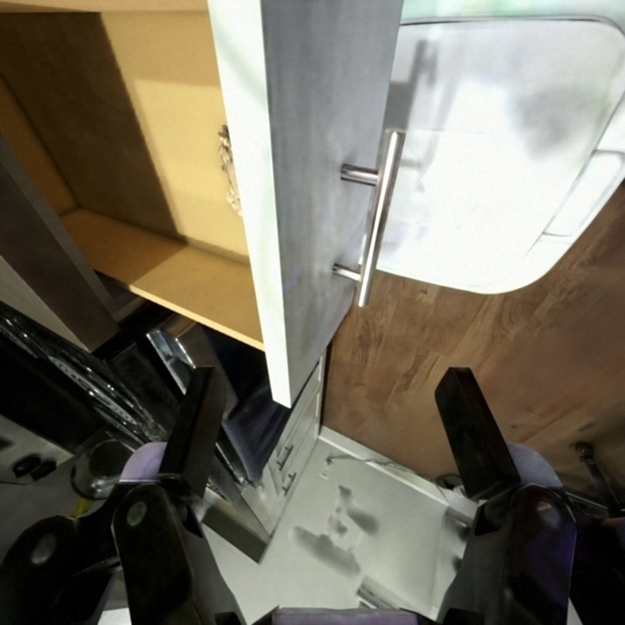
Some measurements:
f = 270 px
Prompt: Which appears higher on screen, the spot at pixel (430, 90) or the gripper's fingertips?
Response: the spot at pixel (430, 90)

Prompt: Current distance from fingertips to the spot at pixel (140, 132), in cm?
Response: ~34 cm

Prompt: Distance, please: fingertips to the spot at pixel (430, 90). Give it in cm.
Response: ~31 cm

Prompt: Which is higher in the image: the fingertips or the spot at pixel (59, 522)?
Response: the fingertips

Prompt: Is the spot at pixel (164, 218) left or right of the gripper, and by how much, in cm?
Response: left 21 cm

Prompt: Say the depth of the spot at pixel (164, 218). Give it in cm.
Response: ~37 cm

